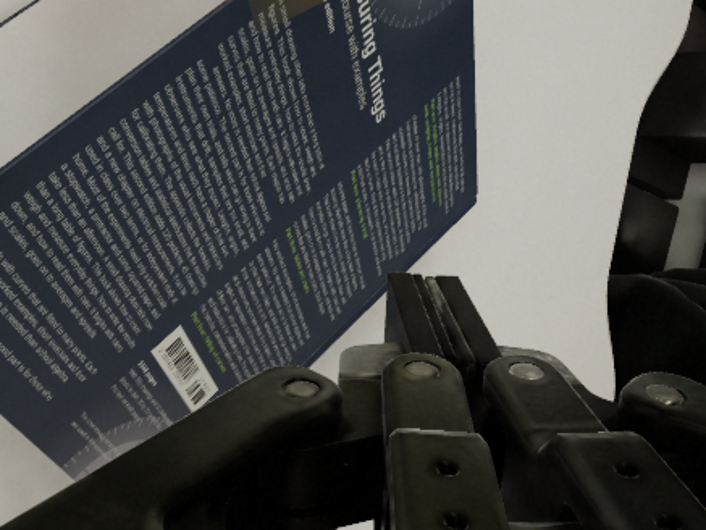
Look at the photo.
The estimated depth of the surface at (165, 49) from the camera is 22.5 cm.
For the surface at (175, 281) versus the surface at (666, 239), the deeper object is the surface at (666, 239).
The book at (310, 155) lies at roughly 30.3 cm from the camera.
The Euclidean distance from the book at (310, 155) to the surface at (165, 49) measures 8.9 cm.
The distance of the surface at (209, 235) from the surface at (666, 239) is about 74.8 cm.
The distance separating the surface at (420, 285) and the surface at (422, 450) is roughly 6.5 cm.
